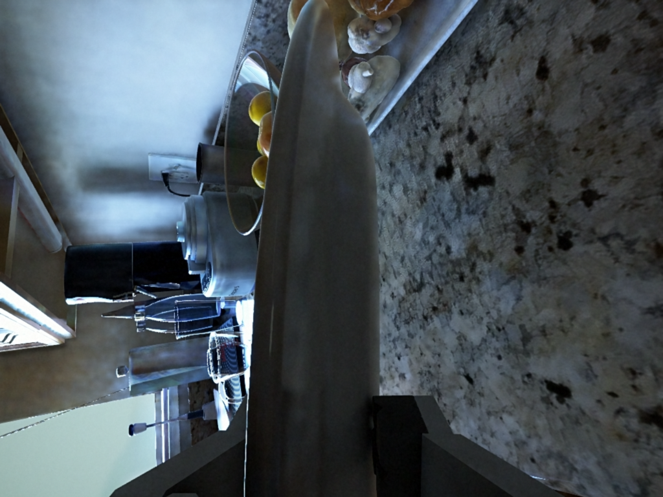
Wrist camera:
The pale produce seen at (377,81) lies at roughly 351mm from the camera.
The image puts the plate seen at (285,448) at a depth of 47mm.
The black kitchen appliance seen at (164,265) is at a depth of 935mm.
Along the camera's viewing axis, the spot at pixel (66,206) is 958mm out.
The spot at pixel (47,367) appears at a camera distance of 1170mm.
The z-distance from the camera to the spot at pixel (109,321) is 1299mm.
